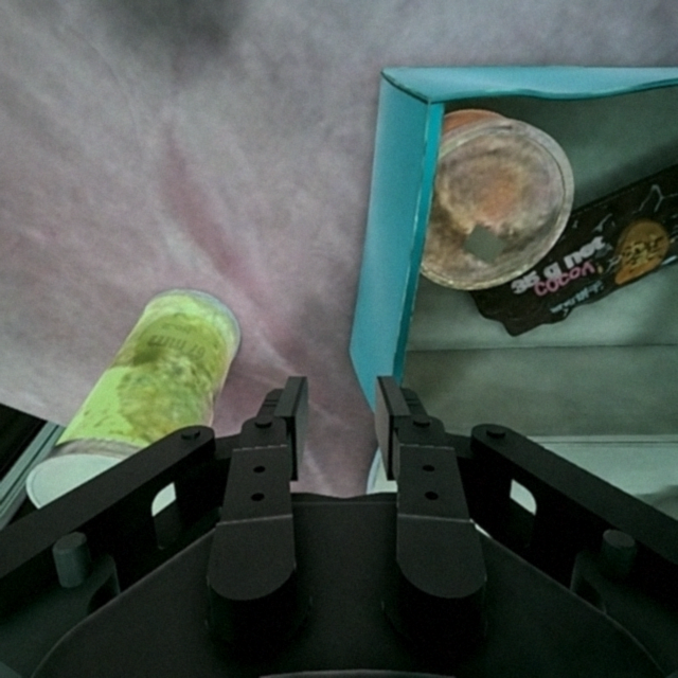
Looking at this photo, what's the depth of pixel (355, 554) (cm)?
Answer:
7.0 centimetres
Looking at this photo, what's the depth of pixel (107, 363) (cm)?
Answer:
35.5 centimetres
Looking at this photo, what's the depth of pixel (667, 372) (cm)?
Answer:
31.5 centimetres
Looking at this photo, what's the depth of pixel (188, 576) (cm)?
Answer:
6.6 centimetres
